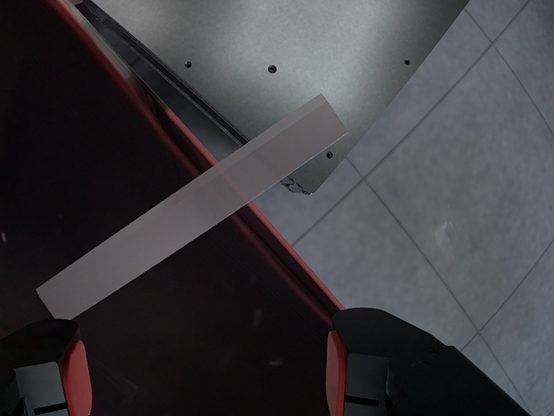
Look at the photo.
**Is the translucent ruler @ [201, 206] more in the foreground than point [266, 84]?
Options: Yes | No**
Yes

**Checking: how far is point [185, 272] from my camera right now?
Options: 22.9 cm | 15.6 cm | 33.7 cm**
22.9 cm

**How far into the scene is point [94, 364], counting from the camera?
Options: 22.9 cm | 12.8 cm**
22.9 cm

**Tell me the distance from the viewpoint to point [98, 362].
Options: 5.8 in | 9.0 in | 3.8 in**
9.0 in

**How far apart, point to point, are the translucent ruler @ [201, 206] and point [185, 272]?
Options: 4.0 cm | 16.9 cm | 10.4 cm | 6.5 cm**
4.0 cm

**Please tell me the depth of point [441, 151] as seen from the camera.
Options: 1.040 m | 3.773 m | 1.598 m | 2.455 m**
1.040 m

